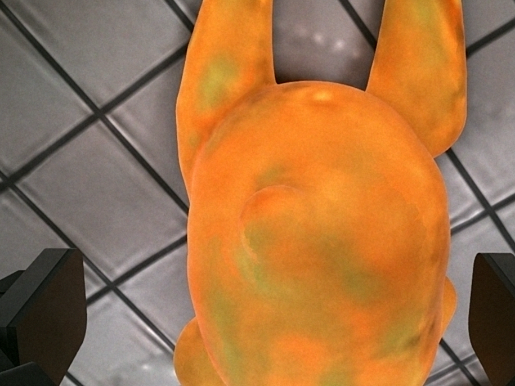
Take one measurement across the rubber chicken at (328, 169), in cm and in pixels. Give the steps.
Real size ~ 6.7 cm
Opposite edges: (180, 168), (440, 171)
Apparent size = sqrt((440 - 180)**2 + (171 - 168)**2) = 260 px
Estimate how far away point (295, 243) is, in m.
0.130
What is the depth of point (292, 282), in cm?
13.5
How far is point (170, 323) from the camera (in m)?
0.229
